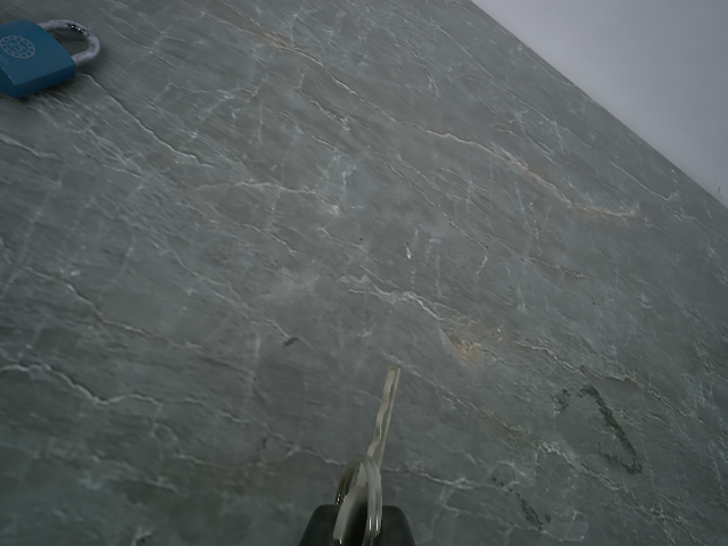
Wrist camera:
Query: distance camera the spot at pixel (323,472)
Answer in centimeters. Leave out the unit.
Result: 16.5
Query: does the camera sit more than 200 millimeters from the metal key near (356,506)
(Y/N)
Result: N.
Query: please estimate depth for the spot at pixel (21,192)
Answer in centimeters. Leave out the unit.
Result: 16.6
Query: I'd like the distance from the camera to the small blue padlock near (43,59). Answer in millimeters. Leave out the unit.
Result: 182
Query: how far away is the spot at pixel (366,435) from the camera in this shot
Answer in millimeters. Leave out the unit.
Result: 178
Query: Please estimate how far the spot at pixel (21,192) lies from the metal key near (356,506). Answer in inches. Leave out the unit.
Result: 5.8
